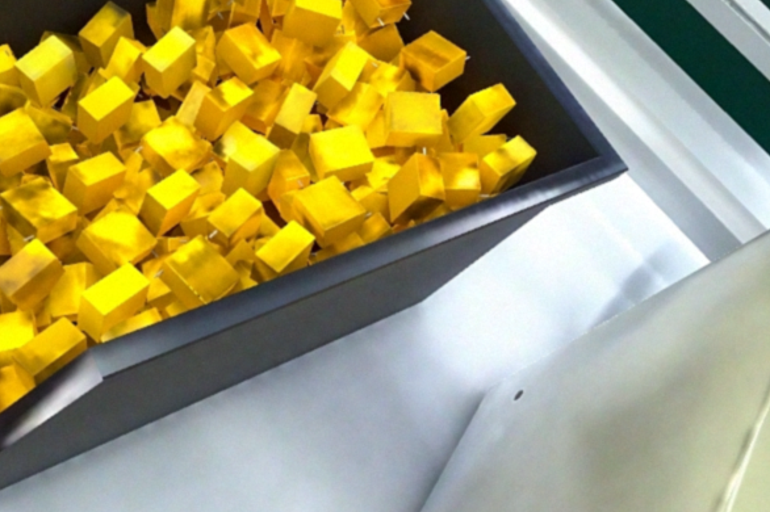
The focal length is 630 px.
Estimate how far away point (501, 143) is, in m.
0.23
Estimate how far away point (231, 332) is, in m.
0.15
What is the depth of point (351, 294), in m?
0.20
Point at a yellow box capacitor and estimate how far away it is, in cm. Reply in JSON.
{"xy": [104, 36], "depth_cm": 21.6}
